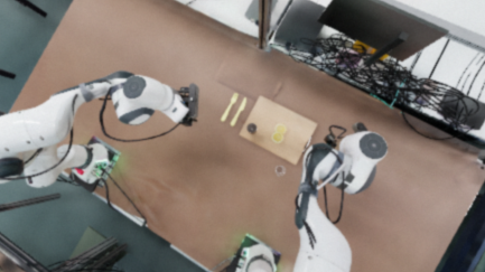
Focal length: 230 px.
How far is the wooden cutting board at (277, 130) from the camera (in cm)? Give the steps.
Actual size ≈ 24.3 cm
Endpoints: (268, 150), (288, 109)
Size in the image = √((288 - 268)² + (150 - 109)²) = 46 px
Depth = focal length · actual size / size in the image = 230 · 24.3 / 46 = 121.5 cm
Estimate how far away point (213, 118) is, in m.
1.241
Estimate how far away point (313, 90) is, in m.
1.187
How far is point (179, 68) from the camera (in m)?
1.287
